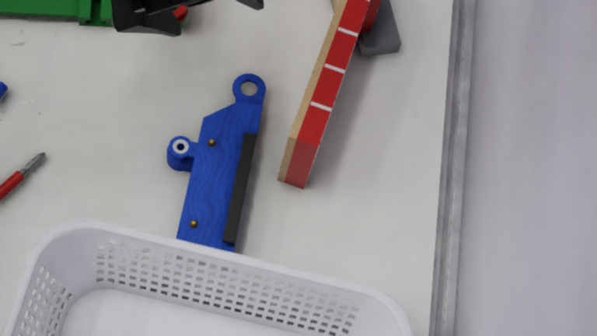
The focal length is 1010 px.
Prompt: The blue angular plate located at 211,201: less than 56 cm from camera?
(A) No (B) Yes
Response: A

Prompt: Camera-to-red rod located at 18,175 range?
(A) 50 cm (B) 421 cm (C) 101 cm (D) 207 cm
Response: C

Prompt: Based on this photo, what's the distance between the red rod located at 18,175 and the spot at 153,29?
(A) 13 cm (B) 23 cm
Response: B

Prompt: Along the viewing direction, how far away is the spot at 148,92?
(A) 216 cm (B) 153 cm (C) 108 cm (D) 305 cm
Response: C

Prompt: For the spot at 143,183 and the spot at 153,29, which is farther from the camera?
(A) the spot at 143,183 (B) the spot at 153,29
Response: A

